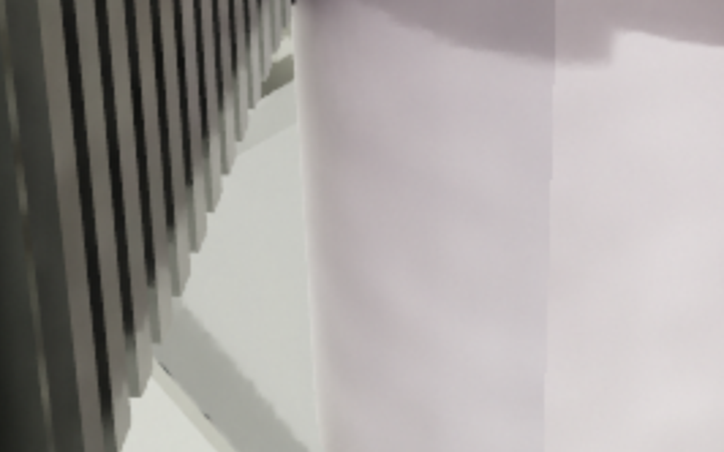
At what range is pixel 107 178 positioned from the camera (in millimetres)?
69

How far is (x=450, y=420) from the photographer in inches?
4.72

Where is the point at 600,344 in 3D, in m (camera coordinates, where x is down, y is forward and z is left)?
(0.007, 0.113, -0.015)

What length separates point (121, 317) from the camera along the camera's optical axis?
0.072 m

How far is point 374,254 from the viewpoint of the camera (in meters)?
0.117

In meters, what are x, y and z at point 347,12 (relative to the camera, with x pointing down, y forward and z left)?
(-0.013, 0.109, 0.001)

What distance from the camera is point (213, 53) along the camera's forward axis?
0.089 meters

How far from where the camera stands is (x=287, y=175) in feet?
0.971

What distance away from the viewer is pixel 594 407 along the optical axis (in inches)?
4.58

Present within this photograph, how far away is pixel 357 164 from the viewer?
11.4 cm

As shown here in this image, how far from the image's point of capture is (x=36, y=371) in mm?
64

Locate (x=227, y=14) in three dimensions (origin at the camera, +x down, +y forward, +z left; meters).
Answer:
(-0.011, 0.092, 0.007)
